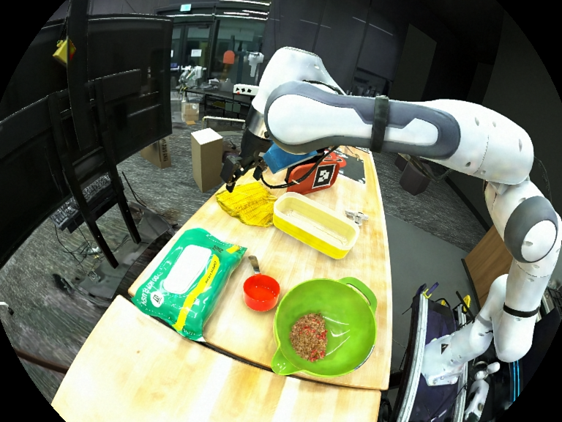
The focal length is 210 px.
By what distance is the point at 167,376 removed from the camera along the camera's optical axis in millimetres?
244

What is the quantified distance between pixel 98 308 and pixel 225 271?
1.456 metres

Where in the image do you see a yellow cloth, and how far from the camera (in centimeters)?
(257,206), 63.6 centimeters

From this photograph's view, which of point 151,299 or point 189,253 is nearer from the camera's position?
point 151,299

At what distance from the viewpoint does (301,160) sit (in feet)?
1.298

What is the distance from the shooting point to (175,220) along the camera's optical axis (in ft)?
5.923

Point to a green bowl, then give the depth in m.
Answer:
(342, 317), 0.382 m

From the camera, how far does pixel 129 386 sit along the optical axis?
200 mm

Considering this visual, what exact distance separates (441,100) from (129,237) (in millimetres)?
1759

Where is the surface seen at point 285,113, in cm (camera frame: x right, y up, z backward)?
(0.6, 11.4, -22.6)

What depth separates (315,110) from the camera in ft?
0.704

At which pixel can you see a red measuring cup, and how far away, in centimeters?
[257,286], 43.1 centimeters

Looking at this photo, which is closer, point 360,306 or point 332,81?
point 332,81

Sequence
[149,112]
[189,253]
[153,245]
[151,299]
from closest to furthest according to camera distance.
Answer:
[151,299], [189,253], [149,112], [153,245]

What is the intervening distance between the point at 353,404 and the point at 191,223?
0.583 m

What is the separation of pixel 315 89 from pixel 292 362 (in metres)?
0.407

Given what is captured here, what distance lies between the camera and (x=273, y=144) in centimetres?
37.1

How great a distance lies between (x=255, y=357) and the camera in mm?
314

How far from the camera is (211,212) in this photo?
1.917 feet

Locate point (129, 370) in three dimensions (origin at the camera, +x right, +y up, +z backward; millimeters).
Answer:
(-276, -289, -224)

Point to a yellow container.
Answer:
(343, 234)
